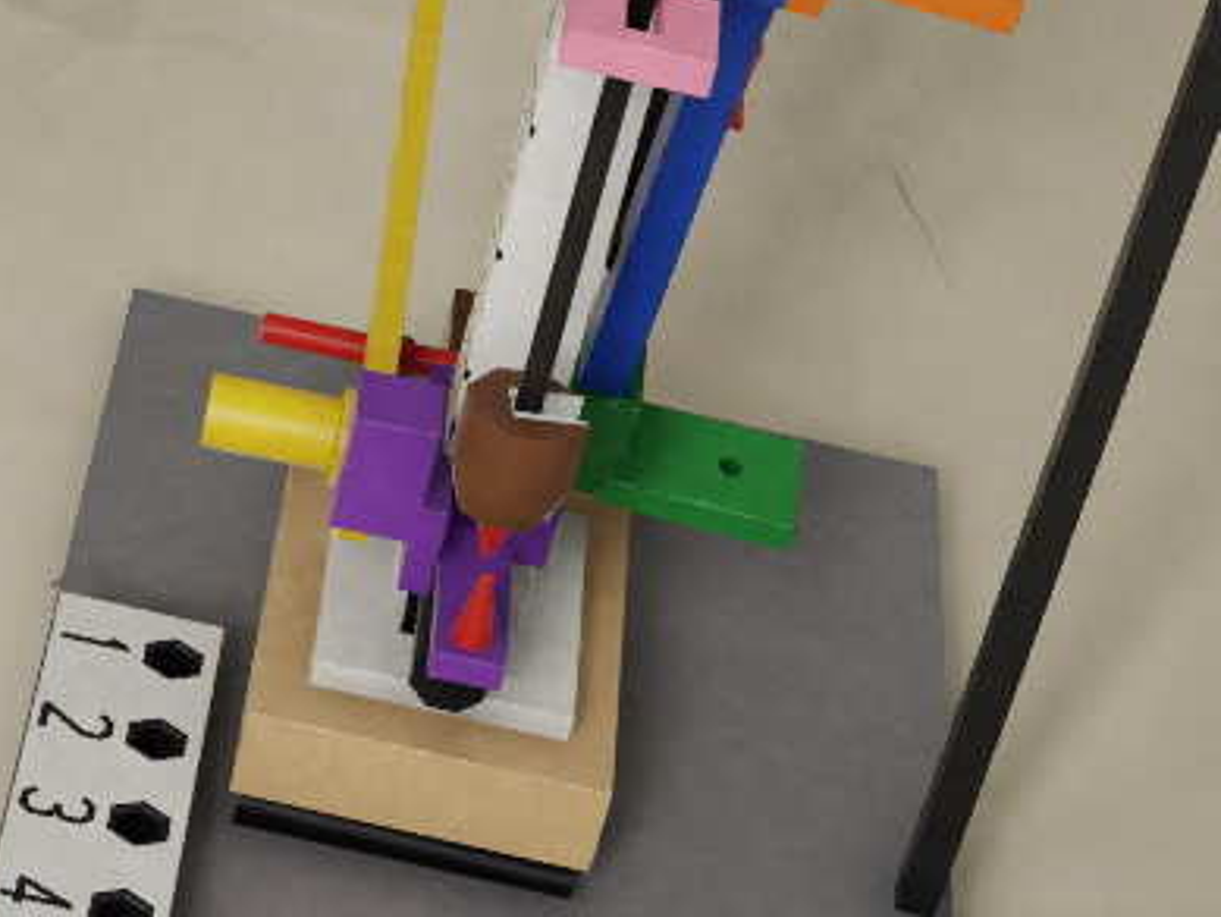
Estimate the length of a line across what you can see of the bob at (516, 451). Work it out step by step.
Physical size ~ 2.4 cm
Opposite edges: (452, 434), (577, 468)
Size in the image = sqrt((577 - 452)**2 + (468 - 434)**2) = 130 px
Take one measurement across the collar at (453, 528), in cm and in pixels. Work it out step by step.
Physical size ~ 5.3 cm
Opposite edges: (358, 383), (508, 611)
Size in the image = sqrt((508 - 358)**2 + (611 - 383)**2) = 273 px
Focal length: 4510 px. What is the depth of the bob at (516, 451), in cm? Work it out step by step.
Distance from the camera = focal length * physical size / size in the image = 4510 * 2.4 / 130 = 83.3 cm
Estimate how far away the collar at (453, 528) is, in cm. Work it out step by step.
Distance from the camera = focal length * physical size / size in the image = 4510 * 5.3 / 273 = 87.6 cm
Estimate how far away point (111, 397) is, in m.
1.000
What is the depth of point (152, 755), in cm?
89.1
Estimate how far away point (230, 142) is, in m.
1.121
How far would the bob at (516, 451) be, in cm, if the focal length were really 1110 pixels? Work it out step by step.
Distance from the camera = focal length * physical size / size in the image = 1110 * 2.4 / 130 = 20.5 cm
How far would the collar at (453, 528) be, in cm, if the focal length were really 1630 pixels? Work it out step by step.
Distance from the camera = focal length * physical size / size in the image = 1630 * 5.3 / 273 = 31.6 cm
